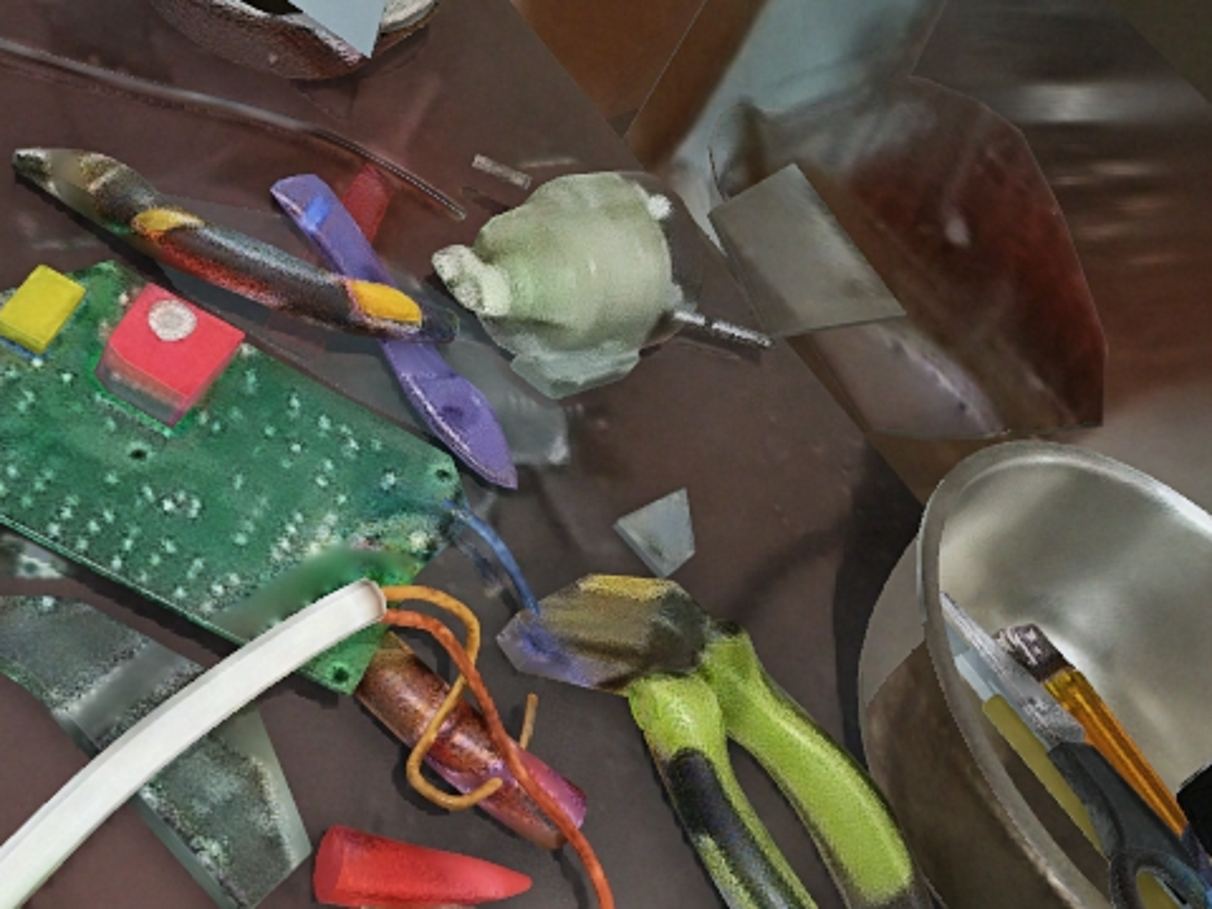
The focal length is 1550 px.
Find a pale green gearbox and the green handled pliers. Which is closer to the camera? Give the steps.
Pale green gearbox: at (587, 311), depth ≈ 42.5 cm
Green handled pliers: at (667, 672), depth ≈ 38.2 cm
Compare the depths: 38.2 < 42.5
Closer: green handled pliers
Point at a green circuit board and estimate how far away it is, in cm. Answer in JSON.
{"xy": [178, 415], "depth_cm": 34.3}
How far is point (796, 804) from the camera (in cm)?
39.1
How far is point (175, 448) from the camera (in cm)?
34.4
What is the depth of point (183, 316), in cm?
34.7
